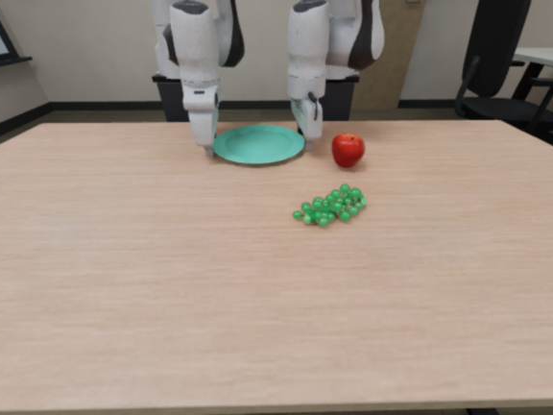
Which has the larger distance to the camera, the plate at (237, 141) or the red apple at (348, 152)?
(A) the red apple
(B) the plate
Answer: (B)
For point (444, 307) and point (348, 141), whose distance to the camera is larger?
(A) point (444, 307)
(B) point (348, 141)
Answer: (B)
Where along the depth axis is point (46, 369), counting from the camera?
(A) 0.81 meters
(B) 0.38 meters
(C) 0.56 meters
(D) 0.26 meters
Answer: (D)
Estimate the true distance between the plate at (237, 141) and point (412, 293).
(A) 0.55 meters
(B) 0.27 meters
Answer: (A)
How far is point (253, 337) located from the red apple at (348, 152)?
(A) 0.41 meters
(B) 0.74 meters
(C) 0.23 meters
Answer: (A)
Is point (253, 337) in front of point (278, 226), as seen from the camera?
(A) No
(B) Yes
Answer: (B)
What is the depth value of point (76, 224)?
(A) 0.44 meters
(B) 0.92 meters
(C) 1.93 meters
Answer: (A)
